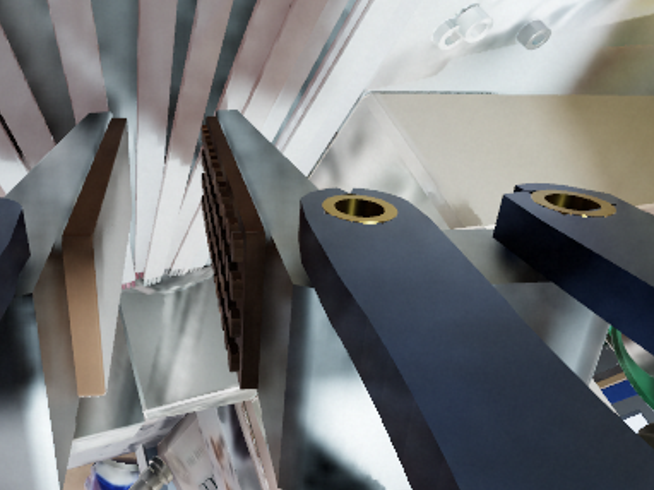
**Kindly provide the distance between the spot at x=5, y=187 and the spot at x=175, y=184. [centimeters]**
3.8

**please estimate depth for the spot at x=5, y=187
[centimeters]**
9.6

**how far is the spot at x=154, y=489 from the spot at x=612, y=331 in real life
[centimeters]**
26.8

**depth from camera for the spot at x=175, y=184
[centimeters]**
11.8

**Depth reading at the spot at x=612, y=331, in centimeters?**
30.7

